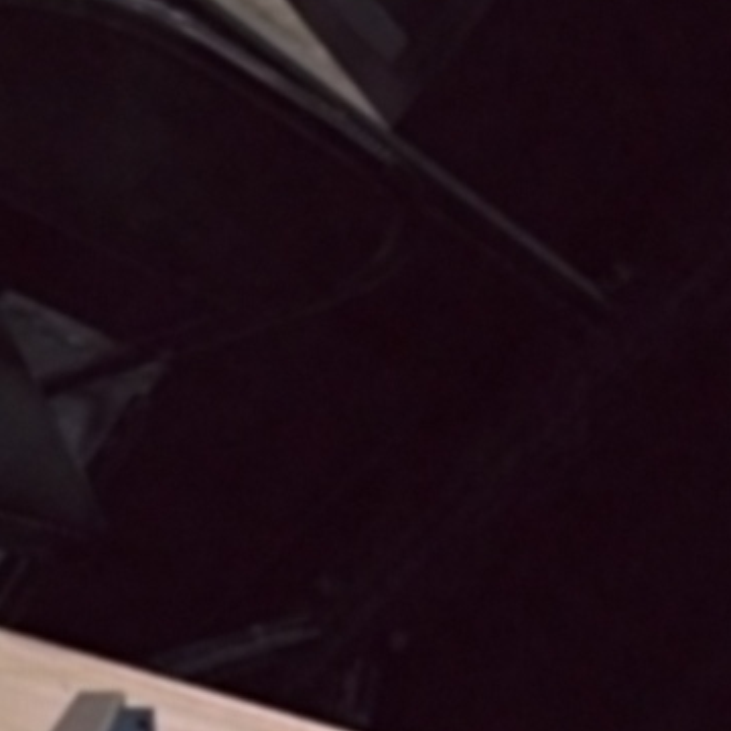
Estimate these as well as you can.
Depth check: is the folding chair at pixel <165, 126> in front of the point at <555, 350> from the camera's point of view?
yes
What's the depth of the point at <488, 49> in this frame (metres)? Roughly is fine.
Roughly 1.53 m from the viewpoint.
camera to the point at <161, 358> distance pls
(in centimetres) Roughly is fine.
Somewhere near 132 cm.
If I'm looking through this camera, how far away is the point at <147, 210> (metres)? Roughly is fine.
The depth is 1.08 m.
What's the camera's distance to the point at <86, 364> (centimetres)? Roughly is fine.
Approximately 135 cm.
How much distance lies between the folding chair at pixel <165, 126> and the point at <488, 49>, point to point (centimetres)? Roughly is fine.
That's roughly 60 cm.
